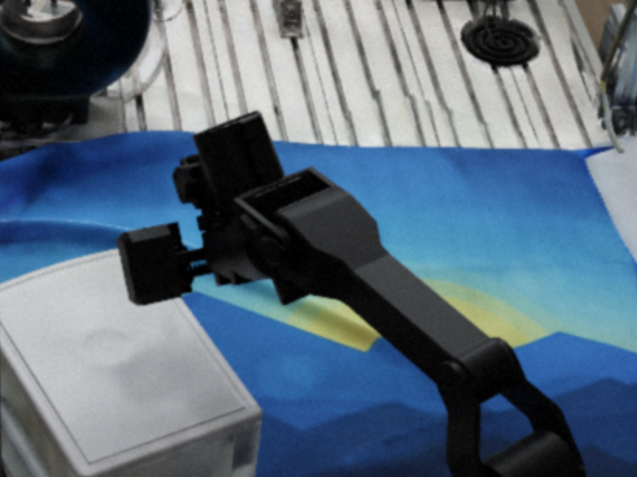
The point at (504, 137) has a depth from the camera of 7 feet.
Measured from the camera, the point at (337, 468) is 6 feet away.
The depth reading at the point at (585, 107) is 8 feet.
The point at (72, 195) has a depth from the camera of 7 feet.
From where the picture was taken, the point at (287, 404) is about 6 feet away.
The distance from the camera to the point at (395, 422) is 6 feet.
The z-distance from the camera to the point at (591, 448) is 6 feet.
